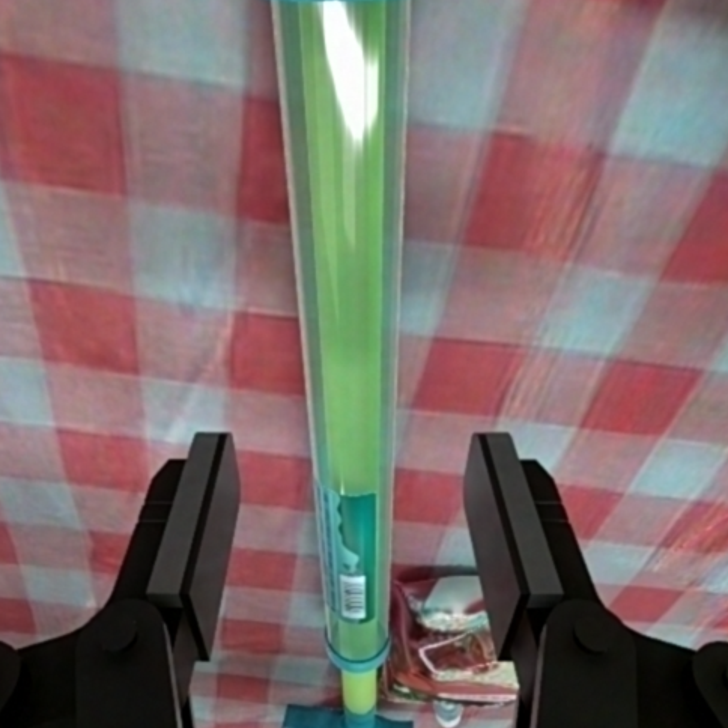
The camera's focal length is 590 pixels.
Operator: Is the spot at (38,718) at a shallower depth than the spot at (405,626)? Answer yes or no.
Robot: Yes.
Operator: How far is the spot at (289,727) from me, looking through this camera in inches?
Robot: In camera coordinates, the spot at (289,727) has a depth of 13.1 inches.
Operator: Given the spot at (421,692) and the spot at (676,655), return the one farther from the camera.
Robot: For the spot at (421,692) versus the spot at (676,655), the deeper object is the spot at (421,692).
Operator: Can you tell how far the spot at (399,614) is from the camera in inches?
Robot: The spot at (399,614) appears at a camera distance of 10.8 inches.
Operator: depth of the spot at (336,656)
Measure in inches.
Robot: Relative to the camera, the spot at (336,656) sits at a depth of 10.1 inches.
